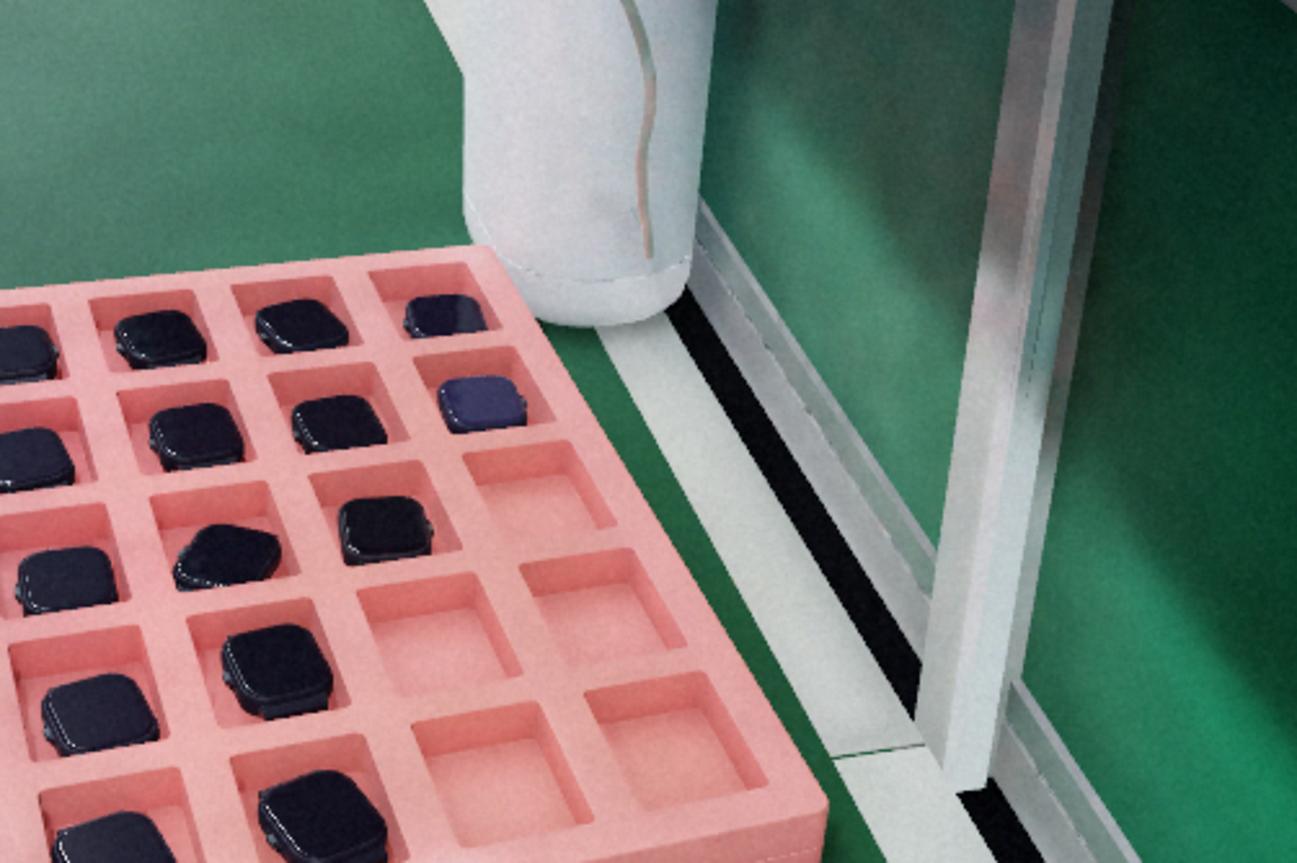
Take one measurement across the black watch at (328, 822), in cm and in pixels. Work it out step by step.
Physical span ≈ 4.7 cm
Endpoints: (266, 835), (379, 812)
Span in pixels = √((379 - 266)² + (835 - 812)²) = 115 px
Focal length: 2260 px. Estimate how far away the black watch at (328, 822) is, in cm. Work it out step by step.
Distance = focal length · physical span / span in pixels = 2260 · 4.7 / 115 = 92.4 cm
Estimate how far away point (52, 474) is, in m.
1.126
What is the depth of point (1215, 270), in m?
0.811
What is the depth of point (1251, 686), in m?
0.816
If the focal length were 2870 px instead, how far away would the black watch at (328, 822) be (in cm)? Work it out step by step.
Distance = focal length · physical span / span in pixels = 2870 · 4.7 / 115 = 117.3 cm
